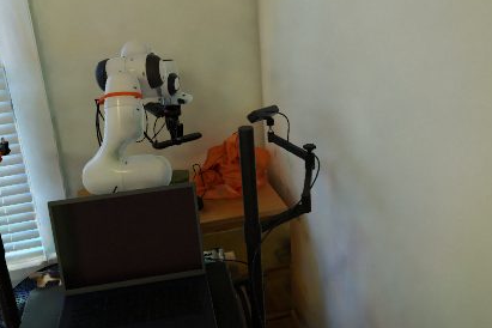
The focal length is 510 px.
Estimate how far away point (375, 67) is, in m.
1.260
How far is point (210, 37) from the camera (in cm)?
220.3
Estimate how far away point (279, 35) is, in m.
1.964
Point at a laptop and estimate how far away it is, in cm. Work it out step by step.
Position in the image: (121, 291)
Endpoints: (62, 287), (205, 265)
Span in the image = sqrt((205 - 62)**2 + (287 - 265)**2) = 145 px
Physical span ~ 35.0 cm
Depth = focal length * physical span / span in the image = 510 * 35.0 / 145 = 123.1 cm
